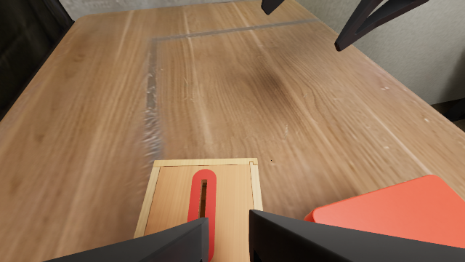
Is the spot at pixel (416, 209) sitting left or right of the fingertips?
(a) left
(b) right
(b) right
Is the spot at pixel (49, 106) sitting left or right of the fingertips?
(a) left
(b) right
(a) left
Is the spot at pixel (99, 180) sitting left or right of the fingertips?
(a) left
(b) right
(a) left
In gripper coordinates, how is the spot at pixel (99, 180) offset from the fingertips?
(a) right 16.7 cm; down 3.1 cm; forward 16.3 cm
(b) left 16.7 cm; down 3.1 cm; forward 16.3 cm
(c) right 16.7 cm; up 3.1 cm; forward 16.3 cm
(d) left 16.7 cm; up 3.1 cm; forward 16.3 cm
(b) left 16.7 cm; down 3.1 cm; forward 16.3 cm
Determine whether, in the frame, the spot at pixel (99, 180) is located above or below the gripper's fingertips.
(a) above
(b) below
(a) above
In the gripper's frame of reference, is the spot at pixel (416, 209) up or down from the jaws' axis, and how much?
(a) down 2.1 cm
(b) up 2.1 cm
(a) down 2.1 cm
